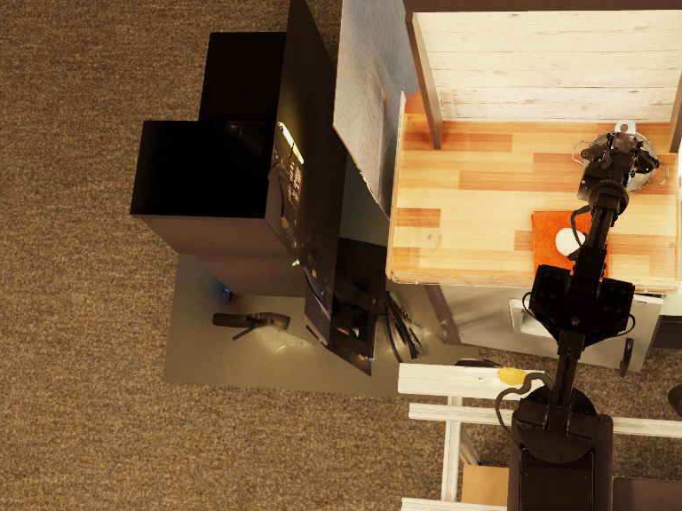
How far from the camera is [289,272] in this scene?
6.633 ft

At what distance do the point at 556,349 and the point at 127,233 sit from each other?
893mm

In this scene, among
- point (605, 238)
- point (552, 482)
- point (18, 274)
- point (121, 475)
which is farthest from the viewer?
point (18, 274)

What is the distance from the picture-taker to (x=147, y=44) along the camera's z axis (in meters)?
2.421

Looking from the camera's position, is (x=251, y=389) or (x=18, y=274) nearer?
(x=251, y=389)

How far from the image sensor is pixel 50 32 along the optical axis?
2.475m

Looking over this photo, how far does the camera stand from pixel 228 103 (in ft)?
6.448

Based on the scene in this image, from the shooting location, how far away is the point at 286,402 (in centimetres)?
214.2

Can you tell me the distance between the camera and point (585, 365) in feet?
6.763

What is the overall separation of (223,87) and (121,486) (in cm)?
78.2

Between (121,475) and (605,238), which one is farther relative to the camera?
(121,475)

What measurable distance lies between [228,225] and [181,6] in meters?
0.868

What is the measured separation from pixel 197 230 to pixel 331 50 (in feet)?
2.332

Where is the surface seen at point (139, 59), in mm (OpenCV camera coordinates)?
(-428, -417, 2414)

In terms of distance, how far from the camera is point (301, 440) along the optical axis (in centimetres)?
211.5

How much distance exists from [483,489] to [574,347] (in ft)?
2.395

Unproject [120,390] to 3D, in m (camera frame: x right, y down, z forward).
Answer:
(-0.430, 0.264, 2.208)

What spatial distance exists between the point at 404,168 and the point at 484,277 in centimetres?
20.3

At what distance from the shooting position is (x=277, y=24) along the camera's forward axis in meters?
2.378

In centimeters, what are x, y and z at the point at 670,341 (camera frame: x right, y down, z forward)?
(57.7, 15.0, 201.8)

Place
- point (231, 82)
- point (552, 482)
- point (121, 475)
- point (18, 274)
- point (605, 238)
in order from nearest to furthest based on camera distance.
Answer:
point (605, 238)
point (552, 482)
point (231, 82)
point (121, 475)
point (18, 274)

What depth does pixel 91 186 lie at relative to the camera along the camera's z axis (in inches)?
92.44

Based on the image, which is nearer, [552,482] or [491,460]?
[552,482]
